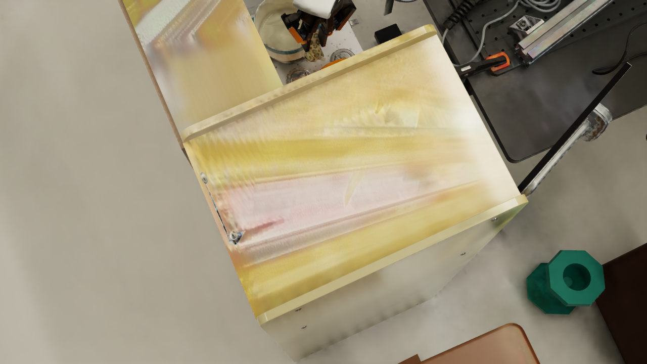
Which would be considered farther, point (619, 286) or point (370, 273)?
point (619, 286)

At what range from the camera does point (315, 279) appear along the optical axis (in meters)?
1.024

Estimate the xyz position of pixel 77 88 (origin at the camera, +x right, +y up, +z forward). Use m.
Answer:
(-0.676, 0.256, 2.178)

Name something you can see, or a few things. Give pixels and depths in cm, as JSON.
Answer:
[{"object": "teal hourglass-shaped holder", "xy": [581, 273], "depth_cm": 188.2}]

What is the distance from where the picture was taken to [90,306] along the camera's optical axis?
2020mm

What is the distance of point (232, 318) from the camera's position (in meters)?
2.010

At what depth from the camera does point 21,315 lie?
2014 mm

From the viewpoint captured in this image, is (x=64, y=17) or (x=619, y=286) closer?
(x=619, y=286)

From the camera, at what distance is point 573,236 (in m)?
2.061

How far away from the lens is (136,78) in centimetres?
218.5

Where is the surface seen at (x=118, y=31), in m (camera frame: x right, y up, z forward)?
(-0.574, 0.423, 2.224)

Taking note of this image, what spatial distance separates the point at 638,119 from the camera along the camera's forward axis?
2146 mm

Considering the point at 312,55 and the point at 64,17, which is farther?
the point at 64,17

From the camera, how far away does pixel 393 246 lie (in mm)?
1036

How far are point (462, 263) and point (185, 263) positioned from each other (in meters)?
0.849

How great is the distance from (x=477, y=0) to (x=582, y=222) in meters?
0.884

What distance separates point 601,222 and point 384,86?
3.912 feet

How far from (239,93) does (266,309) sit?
308mm
